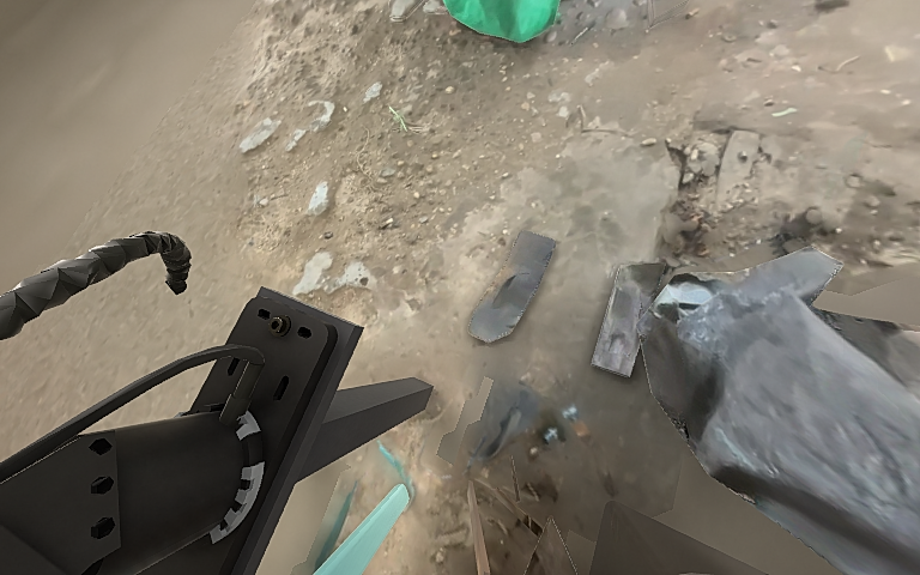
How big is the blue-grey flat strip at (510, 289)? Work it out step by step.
Real span ≈ 23.7 cm
Endpoints: (481, 340), (543, 236)
Span in pixels = √((543 - 481)² + (340 - 236)²) = 121 px
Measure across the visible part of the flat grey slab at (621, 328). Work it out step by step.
Real span ≈ 19.8 cm
Endpoints: (608, 371), (643, 263)
Span in pixels = √((643 - 608)² + (371 - 263)²) = 114 px
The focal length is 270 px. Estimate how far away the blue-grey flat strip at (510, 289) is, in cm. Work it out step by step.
Depth = focal length · real span / span in pixels = 270 · 23.7 / 121 = 52.9 cm
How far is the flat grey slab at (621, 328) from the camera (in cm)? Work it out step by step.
Depth = focal length · real span / span in pixels = 270 · 19.8 / 114 = 46.9 cm
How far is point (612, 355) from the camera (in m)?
0.45
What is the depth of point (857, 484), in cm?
20.7
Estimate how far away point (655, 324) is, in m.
0.41
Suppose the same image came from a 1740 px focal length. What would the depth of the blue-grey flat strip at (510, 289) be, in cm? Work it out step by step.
Depth = focal length · real span / span in pixels = 1740 · 23.7 / 121 = 340.8 cm
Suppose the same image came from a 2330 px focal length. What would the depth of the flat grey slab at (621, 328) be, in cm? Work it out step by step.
Depth = focal length · real span / span in pixels = 2330 · 19.8 / 114 = 404.7 cm
